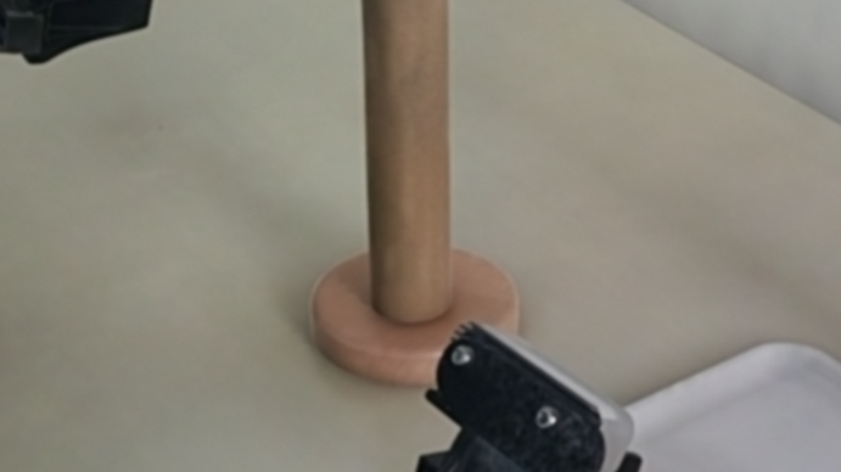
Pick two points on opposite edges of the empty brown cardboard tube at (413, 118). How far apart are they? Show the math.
Actual size ~ 5.0 cm
Edges: (364, 120), (450, 117)
Size in the image = sqrt((450 - 364)**2 + (120 - 117)**2) = 86 px
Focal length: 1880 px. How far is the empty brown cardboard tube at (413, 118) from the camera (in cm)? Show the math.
Distance from the camera = focal length * actual size / size in the image = 1880 * 5.0 / 86 = 109.3 cm
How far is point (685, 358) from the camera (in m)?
1.168
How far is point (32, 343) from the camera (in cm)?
114.4
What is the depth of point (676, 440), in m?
1.086
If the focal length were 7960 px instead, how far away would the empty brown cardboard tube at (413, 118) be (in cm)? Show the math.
Distance from the camera = focal length * actual size / size in the image = 7960 * 5.0 / 86 = 462.8 cm
